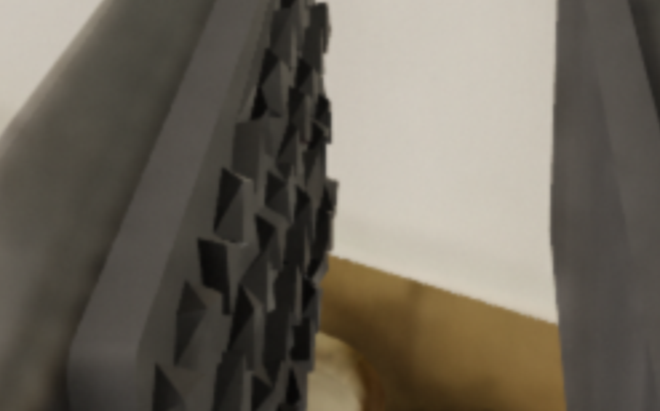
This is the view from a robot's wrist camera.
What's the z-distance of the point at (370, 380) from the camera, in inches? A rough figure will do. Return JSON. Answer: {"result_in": 12}
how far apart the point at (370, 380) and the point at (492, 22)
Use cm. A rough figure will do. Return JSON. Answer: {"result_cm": 17}
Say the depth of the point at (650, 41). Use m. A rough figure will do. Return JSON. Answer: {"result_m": 0.06}
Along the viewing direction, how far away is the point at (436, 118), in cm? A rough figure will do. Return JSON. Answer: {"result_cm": 14}
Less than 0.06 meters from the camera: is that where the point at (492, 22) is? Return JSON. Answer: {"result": false}
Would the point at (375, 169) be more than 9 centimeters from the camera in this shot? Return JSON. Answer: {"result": true}
